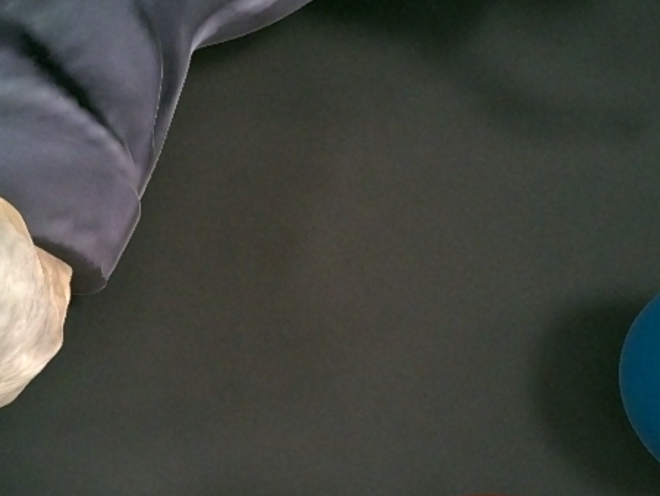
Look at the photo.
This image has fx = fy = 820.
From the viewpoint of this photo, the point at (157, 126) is 22.1 centimetres away.
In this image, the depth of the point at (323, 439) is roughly 23.5 centimetres.
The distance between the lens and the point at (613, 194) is 27.8 centimetres.
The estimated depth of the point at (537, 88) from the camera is 28.7 centimetres.
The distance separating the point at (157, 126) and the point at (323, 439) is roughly 10.0 centimetres.
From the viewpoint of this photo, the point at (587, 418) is 25.0 centimetres away.
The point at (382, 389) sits 24.3 centimetres from the camera.
